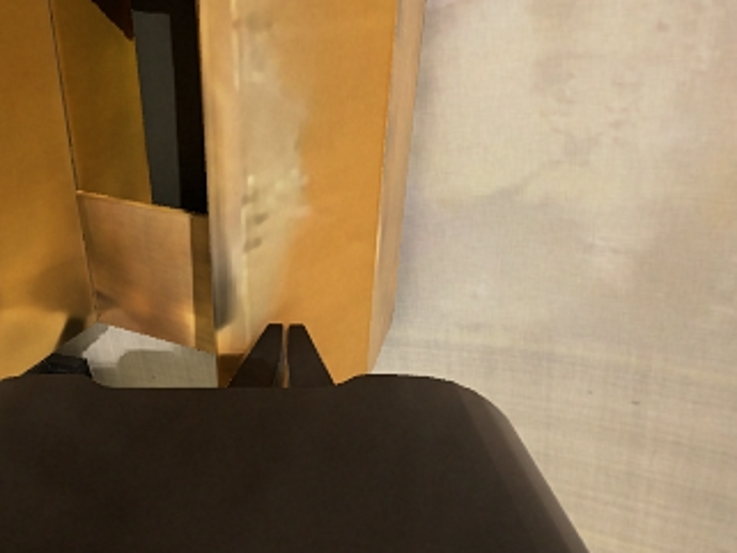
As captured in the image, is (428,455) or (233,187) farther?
(233,187)

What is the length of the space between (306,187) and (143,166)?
0.13m

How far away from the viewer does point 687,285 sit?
0.695 ft

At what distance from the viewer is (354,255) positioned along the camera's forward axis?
173mm

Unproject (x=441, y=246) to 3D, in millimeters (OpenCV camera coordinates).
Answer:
(29, -13, 236)

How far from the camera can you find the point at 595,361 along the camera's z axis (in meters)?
0.24

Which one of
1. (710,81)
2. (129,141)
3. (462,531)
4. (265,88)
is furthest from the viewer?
(129,141)

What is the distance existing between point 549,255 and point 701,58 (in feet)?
0.27

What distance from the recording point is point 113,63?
20.7cm

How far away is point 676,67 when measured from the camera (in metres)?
0.18

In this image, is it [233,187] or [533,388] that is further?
[533,388]

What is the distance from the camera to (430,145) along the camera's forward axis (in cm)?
21.6

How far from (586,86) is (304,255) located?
0.11 meters

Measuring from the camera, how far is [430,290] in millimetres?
247

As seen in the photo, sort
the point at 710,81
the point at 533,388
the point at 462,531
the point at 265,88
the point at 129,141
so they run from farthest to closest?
1. the point at 533,388
2. the point at 129,141
3. the point at 710,81
4. the point at 265,88
5. the point at 462,531

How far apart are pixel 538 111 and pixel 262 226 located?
0.367 feet

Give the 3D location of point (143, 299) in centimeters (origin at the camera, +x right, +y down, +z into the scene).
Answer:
(-8.8, 0.9, 22.0)

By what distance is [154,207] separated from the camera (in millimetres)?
195

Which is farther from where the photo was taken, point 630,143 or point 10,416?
point 630,143

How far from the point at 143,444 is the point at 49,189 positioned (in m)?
0.19

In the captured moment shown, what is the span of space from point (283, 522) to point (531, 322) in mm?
223

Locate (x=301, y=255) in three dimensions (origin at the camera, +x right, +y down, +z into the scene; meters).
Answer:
(-0.018, -0.006, 0.153)

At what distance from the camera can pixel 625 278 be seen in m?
0.22
